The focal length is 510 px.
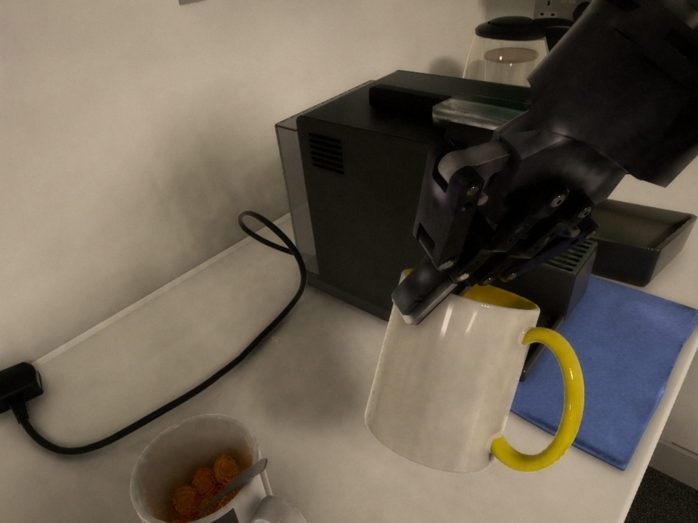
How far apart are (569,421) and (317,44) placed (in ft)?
2.20

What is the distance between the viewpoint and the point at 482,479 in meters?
0.44

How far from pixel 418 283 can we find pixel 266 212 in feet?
1.86

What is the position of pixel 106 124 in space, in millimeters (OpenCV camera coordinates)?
(-269, -153, 571)

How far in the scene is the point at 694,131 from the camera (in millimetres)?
188

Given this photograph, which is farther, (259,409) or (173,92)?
(173,92)

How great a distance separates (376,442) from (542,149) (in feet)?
1.15

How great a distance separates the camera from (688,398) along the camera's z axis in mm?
1234

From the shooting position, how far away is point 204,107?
65.7cm

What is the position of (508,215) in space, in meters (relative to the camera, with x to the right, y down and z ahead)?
(0.071, -0.021, 0.229)

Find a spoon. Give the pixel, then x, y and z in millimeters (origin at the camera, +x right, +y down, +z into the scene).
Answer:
[245,477], at (-69, 143, 340)

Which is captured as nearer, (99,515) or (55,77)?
(99,515)

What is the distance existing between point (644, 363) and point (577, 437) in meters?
0.13

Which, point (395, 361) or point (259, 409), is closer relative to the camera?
point (395, 361)

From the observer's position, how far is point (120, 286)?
2.128 feet

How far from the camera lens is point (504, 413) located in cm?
28.8

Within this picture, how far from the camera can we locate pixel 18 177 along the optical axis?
0.52m

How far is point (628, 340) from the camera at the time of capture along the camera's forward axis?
0.55 metres
